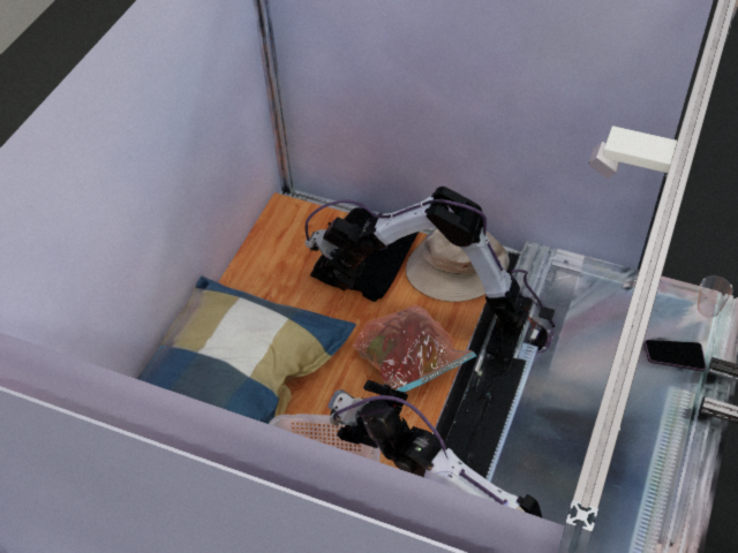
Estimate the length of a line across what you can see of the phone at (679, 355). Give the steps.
True size ≈ 14.3 cm
Opposite edges: (645, 353), (704, 357)
Size in pixels = sqrt((704 - 645)^2 + (357 - 353)^2) = 59 px
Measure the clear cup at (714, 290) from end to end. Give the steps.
True size ≈ 10.8 cm
Opposite edges: (700, 313), (723, 277)
Size in pixels = sqrt((723 - 700)^2 + (313 - 277)^2) = 43 px
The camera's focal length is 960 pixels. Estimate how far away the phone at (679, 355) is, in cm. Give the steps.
Depth = focal length * true size / size in pixels = 960 * 14.3 / 59 = 232.7 cm
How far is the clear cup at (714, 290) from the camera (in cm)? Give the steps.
Depth = focal length * true size / size in pixels = 960 * 10.8 / 43 = 241.1 cm
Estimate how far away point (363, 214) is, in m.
2.760
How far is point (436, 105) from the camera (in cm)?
243.7
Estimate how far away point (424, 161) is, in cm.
260.4
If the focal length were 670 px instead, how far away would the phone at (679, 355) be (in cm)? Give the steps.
Depth = focal length * true size / size in pixels = 670 * 14.3 / 59 = 162.4 cm
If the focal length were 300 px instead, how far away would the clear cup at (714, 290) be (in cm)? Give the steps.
Depth = focal length * true size / size in pixels = 300 * 10.8 / 43 = 75.3 cm
